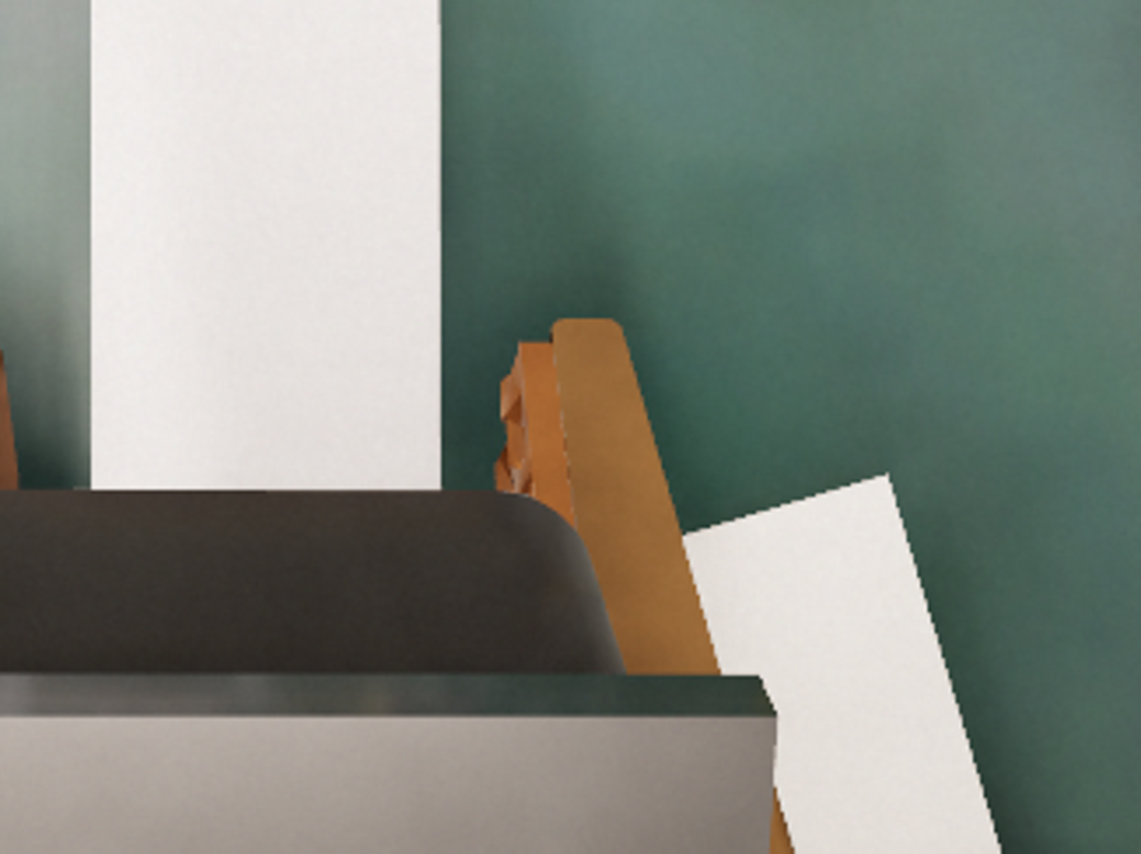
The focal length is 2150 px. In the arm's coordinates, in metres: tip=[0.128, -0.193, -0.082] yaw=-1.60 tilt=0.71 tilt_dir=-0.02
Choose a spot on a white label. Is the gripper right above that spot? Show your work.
White label: at (323, 271)
Spot straight below the gripper: (261, 403)
Error right in the picture ≈ 0.004 m
Error up in the picture ≈ 0.009 m
Picture right, in the arm's axes = (cos(yaw), sin(yaw)) = (cos(-1.60), sin(-1.60)) = (-0.029, -1.000)
Picture up, in the arm's axes = (-sin(yaw), cos(yaw)) = (1.000, -0.029)
Move = error right × picture right + error up × picture up = 0.004 × (-0.029, -1.000) + 0.009 × (1.000, -0.029) = (0.009, -0.004) m
New position = tip + move = (0.128, -0.193) + (0.009, -0.004) = (0.137, -0.197) m
Length of the move = √(0.009² + (-0.004)²) = 0.010 m
Lined up (within 0.02 m)? 0.010 < 0.02, so yes
